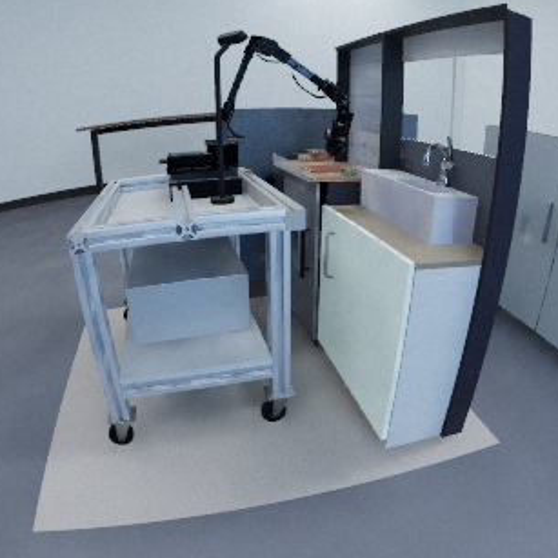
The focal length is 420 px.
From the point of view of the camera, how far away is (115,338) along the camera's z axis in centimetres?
133.2

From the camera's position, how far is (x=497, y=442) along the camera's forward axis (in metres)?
0.86

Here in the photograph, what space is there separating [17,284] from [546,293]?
2.29 m

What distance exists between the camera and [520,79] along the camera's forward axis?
1.961ft

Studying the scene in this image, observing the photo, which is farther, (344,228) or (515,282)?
(515,282)

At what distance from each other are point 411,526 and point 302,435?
13.15 inches

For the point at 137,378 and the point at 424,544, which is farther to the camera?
the point at 137,378

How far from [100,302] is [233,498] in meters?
0.46

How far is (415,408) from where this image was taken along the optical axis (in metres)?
0.84

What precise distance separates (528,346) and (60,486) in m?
1.45

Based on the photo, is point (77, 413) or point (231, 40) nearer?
point (231, 40)

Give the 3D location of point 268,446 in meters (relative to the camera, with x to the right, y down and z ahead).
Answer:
(-0.024, 0.370, 0.884)

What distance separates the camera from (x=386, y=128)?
1051mm

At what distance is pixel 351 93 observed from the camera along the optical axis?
1.30m

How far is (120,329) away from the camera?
1.39 meters

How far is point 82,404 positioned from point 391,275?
0.85m

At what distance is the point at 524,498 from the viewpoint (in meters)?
0.69

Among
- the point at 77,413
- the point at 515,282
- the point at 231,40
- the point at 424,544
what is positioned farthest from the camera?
the point at 515,282

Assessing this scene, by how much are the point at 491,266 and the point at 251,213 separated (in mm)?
456

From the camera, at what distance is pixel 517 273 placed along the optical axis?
1.35m

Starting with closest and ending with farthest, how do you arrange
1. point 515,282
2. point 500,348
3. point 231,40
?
point 231,40, point 500,348, point 515,282

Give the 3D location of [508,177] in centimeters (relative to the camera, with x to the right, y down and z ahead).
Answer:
(40.3, -19.3, 66.5)

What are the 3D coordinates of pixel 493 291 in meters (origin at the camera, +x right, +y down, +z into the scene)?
(0.419, 0.014, 0.754)
